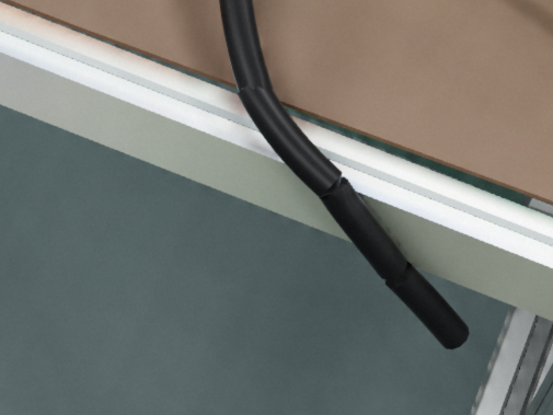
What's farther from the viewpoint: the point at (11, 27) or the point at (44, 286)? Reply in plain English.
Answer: The point at (44, 286) sits farther back.
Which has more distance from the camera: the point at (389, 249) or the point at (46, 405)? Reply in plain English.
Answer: It would be the point at (46, 405).
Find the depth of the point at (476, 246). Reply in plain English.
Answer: Estimated at 34.6 inches.
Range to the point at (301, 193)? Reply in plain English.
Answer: Maybe 34.9 inches.
